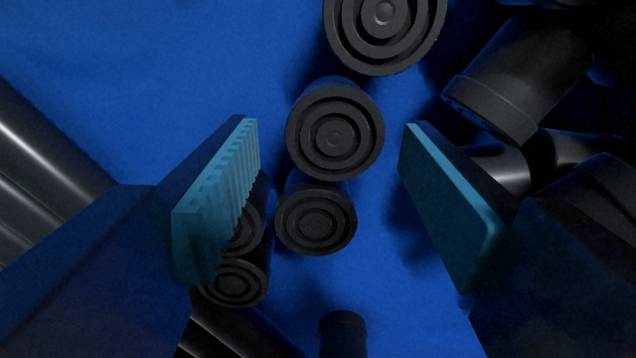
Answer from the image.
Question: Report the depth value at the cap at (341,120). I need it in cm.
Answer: 8.9 cm, roughly.

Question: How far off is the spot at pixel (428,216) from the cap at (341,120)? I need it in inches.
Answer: approx 1.6 in

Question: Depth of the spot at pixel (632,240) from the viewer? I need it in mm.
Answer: Its depth is about 74 mm.

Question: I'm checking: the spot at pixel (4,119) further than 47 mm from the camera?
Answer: yes

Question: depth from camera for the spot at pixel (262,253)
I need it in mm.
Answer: It's 132 mm away.

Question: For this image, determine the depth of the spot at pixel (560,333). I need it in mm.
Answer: Around 33 mm.

